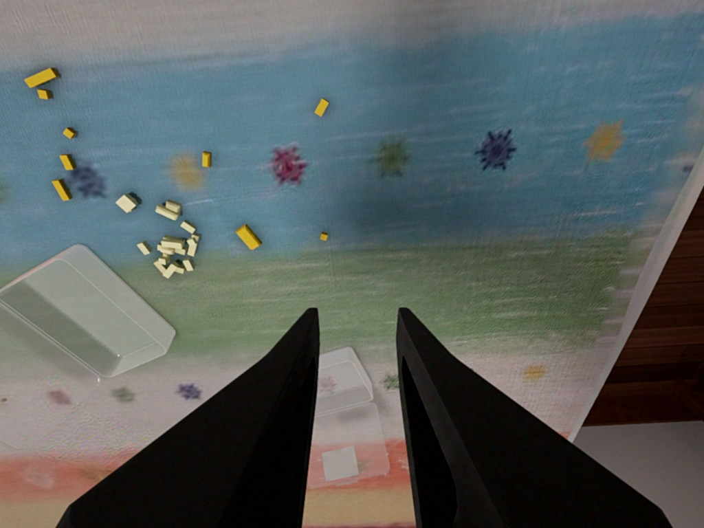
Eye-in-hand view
What is the depth value of the point at x=34, y=226 in centimeters? Use a full sentence.
The point at x=34, y=226 lies at roughly 23.3 centimetres from the camera.
Work out how far the translucent box located at x=110, y=331 is from the camera's viewpoint. Give it in centimeters. Use a full sentence.
The range from the camera to the translucent box located at x=110, y=331 is 28.1 centimetres.
Need depth of the point at x=408, y=209 from the camera. Give it in centimeters. Use a full sentence.
The distance between the lens and the point at x=408, y=209 is 22.8 centimetres.
For this image, determine the depth of the point at x=655, y=368. Give it in centimeters. Use a full sentence.
The scene depth at the point at x=655, y=368 is 142.3 centimetres.
